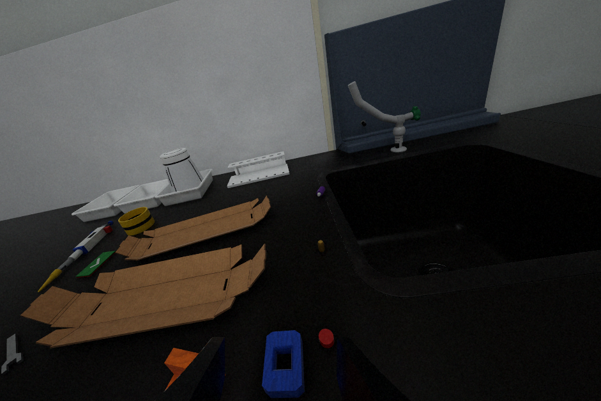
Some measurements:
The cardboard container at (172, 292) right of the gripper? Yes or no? no
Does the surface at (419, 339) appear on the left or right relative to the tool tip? right
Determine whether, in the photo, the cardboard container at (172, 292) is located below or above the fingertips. above
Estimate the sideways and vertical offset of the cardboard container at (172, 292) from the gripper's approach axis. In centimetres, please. left: 19.6 cm; down: 11.8 cm
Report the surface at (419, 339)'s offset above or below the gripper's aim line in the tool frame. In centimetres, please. down: 9.7 cm
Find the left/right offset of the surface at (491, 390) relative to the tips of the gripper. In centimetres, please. right: 20.1 cm
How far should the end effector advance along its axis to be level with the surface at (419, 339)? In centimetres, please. roughly 13.9 cm
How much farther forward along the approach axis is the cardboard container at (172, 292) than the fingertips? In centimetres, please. roughly 28.2 cm
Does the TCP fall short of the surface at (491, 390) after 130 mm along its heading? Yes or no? no
